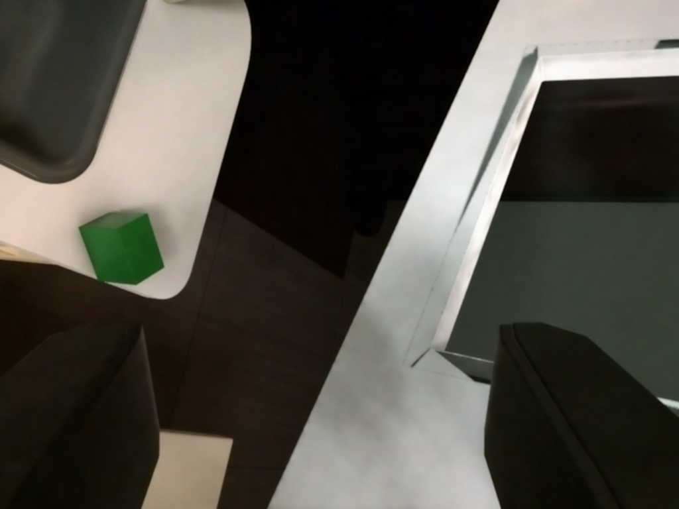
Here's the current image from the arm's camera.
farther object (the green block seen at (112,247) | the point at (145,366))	the green block seen at (112,247)
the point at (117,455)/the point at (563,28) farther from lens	the point at (563,28)
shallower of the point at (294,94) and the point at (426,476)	the point at (426,476)
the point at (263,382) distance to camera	58.5 in
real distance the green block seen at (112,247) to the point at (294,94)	48.4 in
